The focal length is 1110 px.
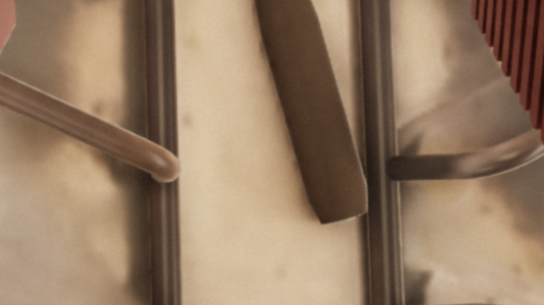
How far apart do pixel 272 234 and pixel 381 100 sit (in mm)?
44

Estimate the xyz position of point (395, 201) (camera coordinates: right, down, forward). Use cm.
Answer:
(3.1, 1.2, 27.9)

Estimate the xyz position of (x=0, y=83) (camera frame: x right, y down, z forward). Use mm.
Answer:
(-52, -13, 209)

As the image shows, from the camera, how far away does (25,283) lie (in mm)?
248

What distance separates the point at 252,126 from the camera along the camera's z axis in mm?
274

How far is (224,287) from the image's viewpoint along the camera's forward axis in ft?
0.875

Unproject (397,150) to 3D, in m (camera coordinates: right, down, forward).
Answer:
(0.033, 0.000, 0.290)

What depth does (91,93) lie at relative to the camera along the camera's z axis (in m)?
0.259

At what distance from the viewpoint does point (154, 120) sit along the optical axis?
258 millimetres

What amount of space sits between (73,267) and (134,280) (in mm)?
15

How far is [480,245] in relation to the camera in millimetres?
297

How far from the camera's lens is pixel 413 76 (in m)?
0.294

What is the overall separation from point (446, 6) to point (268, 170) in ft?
0.229

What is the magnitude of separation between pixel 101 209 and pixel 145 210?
1.1cm

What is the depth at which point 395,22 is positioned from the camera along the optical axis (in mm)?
294

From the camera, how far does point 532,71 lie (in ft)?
0.331

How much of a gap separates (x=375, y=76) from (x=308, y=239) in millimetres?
45
